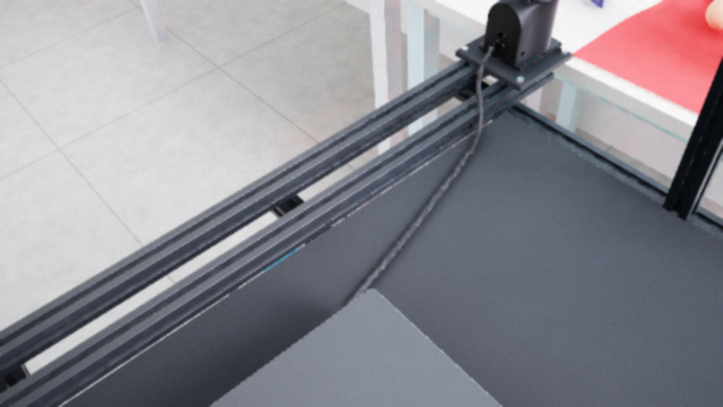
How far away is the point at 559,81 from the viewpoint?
1936 mm

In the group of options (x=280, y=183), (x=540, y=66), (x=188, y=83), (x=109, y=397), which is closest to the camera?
(x=109, y=397)

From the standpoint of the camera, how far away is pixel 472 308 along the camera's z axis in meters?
0.691

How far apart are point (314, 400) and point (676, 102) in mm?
639

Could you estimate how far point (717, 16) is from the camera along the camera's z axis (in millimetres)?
955

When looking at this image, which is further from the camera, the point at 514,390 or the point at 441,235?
the point at 441,235

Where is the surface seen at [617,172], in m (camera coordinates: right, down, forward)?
(0.321, -0.039, 0.821)

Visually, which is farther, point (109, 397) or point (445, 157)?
point (445, 157)

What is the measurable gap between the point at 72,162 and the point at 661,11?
66.74 inches

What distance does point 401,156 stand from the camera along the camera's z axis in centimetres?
82.2

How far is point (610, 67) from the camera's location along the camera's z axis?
0.939m

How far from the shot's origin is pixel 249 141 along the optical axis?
6.663 ft

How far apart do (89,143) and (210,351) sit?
5.274ft

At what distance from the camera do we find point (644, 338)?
25.72 inches

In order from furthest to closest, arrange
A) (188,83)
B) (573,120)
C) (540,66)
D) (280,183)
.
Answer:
(188,83)
(573,120)
(540,66)
(280,183)

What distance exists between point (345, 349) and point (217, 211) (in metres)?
0.278

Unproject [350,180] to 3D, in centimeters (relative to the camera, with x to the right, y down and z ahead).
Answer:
(-1.3, -2.8, 79.9)

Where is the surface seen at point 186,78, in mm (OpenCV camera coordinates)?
(-610, -436, 2283)

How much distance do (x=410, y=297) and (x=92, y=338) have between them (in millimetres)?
332

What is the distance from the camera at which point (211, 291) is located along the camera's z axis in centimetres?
70.8

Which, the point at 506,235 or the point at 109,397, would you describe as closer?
the point at 109,397

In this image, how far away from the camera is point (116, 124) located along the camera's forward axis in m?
2.131

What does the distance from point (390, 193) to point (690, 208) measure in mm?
344
